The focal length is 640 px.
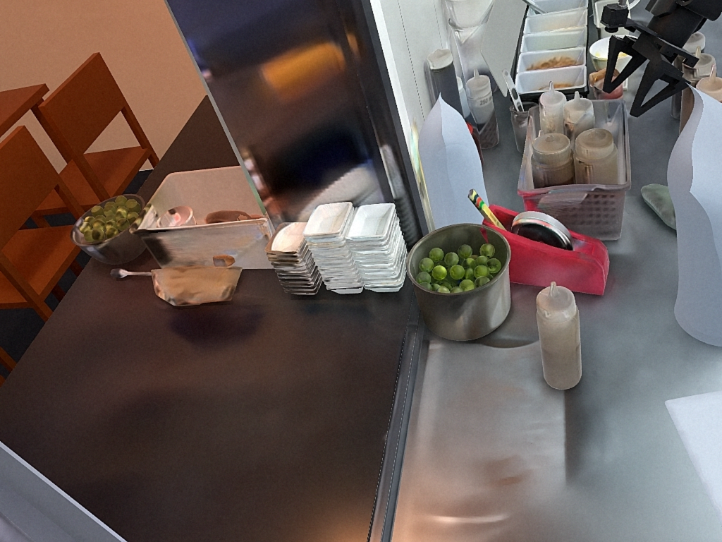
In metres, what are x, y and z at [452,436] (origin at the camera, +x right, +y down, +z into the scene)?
(0.124, 0.224, 0.866)

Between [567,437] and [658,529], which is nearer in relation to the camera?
[658,529]

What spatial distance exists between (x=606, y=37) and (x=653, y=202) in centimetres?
56.2

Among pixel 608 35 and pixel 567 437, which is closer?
pixel 567 437

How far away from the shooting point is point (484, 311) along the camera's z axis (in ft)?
3.059

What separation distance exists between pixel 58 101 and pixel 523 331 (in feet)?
6.395

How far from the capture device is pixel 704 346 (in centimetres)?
86.6

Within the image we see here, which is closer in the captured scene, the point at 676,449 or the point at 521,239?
the point at 676,449

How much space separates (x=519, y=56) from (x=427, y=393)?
2.757ft

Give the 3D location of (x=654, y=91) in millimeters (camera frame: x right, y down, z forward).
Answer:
(613, -375, 1331)

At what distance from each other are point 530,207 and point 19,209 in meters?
1.711

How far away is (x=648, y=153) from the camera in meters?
1.191

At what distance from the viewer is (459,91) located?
1249mm

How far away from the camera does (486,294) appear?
910 mm

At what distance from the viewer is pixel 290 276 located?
1.049m

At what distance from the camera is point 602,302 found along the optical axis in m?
0.965

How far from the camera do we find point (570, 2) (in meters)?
1.562
